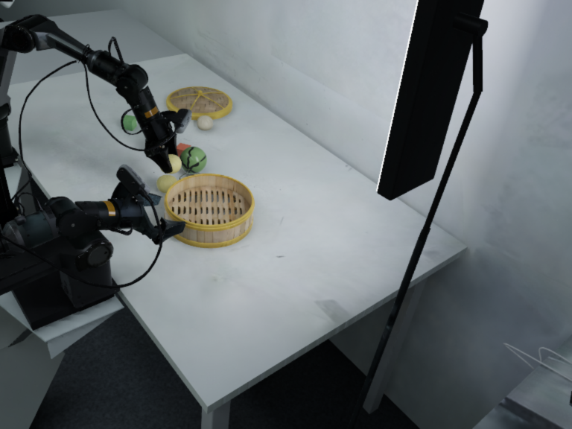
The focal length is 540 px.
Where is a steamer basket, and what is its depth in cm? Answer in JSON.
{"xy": [205, 181], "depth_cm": 142.5}
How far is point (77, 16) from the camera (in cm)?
241.1
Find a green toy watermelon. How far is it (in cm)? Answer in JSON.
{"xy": [191, 154], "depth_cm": 147.0}
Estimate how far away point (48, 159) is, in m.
1.50
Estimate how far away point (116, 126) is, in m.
1.68
